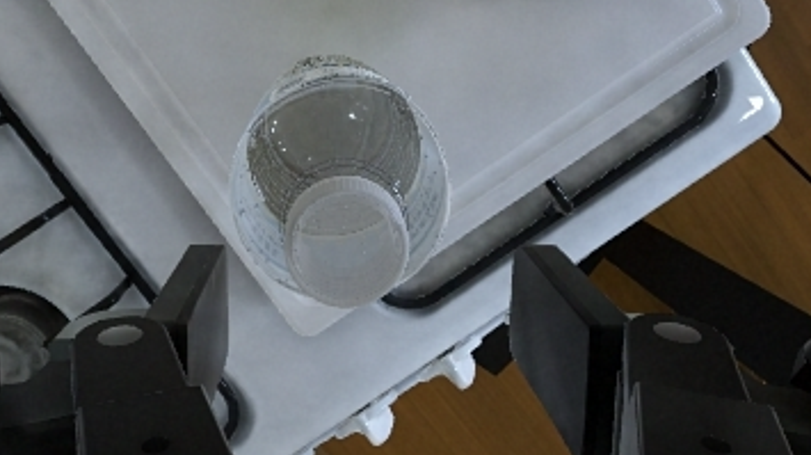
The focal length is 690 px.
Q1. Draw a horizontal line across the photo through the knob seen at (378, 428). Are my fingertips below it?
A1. No.

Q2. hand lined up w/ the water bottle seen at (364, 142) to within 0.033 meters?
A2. Yes.

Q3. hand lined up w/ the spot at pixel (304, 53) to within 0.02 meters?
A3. No.

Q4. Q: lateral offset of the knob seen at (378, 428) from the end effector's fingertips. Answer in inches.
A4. It's 1.1 inches right.

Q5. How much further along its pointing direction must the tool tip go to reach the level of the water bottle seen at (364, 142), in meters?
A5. 0.041 meters forward.

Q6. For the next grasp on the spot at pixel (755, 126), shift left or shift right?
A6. I'm going with right.

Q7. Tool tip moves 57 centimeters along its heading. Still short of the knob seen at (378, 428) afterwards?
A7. No.

